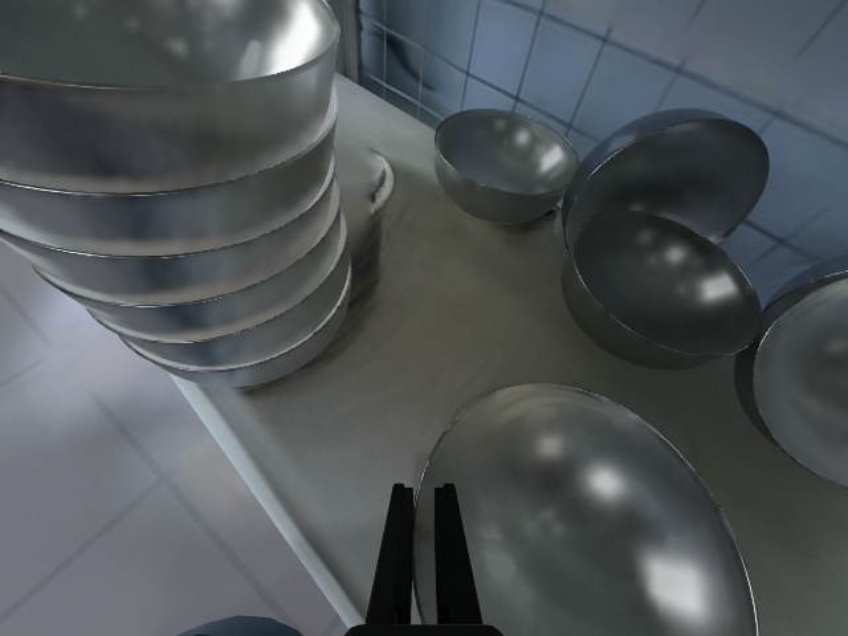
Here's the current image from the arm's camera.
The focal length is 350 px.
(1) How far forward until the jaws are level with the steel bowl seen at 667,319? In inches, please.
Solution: Approx. 5.3 inches.
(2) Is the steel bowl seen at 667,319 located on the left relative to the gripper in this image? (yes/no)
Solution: No.
